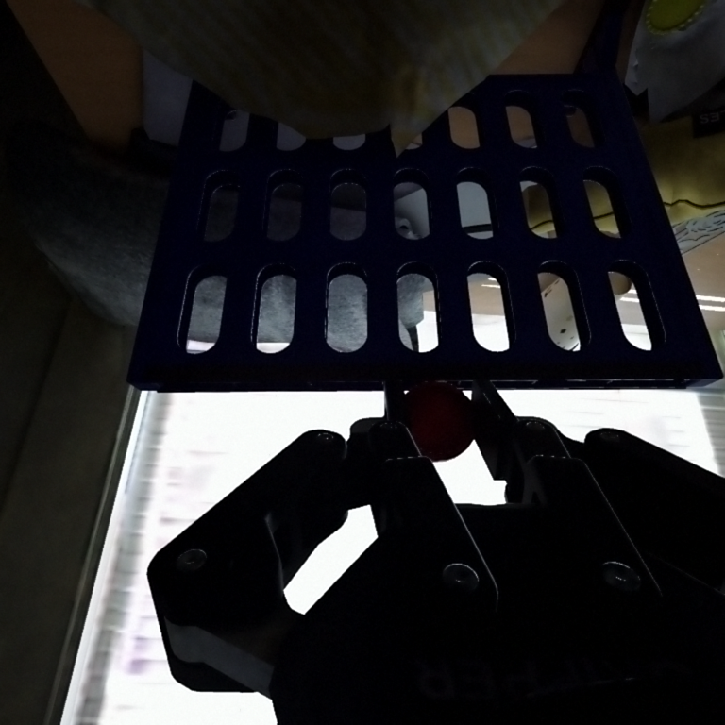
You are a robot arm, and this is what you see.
Say whether the spot at pixel (446, 309) sits closer to the lens than the spot at pixel (662, 545) does. Format: JSON
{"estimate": false}
Say whether the spot at pixel (69, 637) sits closer to the lens than the spot at pixel (361, 358) does. Format: JSON
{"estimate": false}
Say whether the spot at pixel (378, 340) sits closer to the lens than the spot at pixel (71, 233) does. Format: JSON
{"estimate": true}
